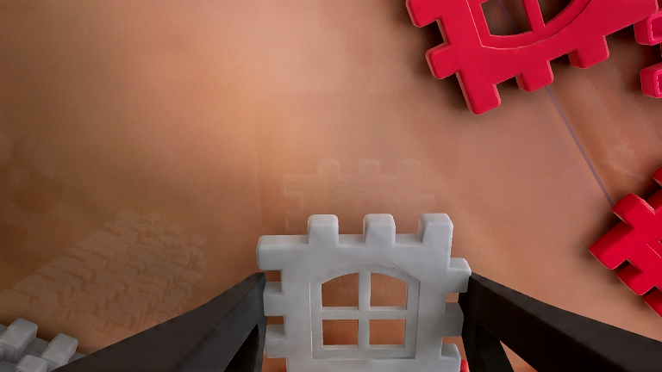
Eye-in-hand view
[request] To aim the TCP right at the grey block tower located at x=22, y=326, is that up or down in the image?
A: up
B: down
[reply] B
[request] Give the along-axis distance from the fingertip plane to the grey block tower located at x=22, y=326.
A: 1.8 centimetres
B: 3.8 centimetres
[reply] A
[request] Which direction and how far sideways to align the fingertips with the grey block tower located at x=22, y=326?
A: right by 11.1 centimetres
B: left by 11.1 centimetres
[reply] B
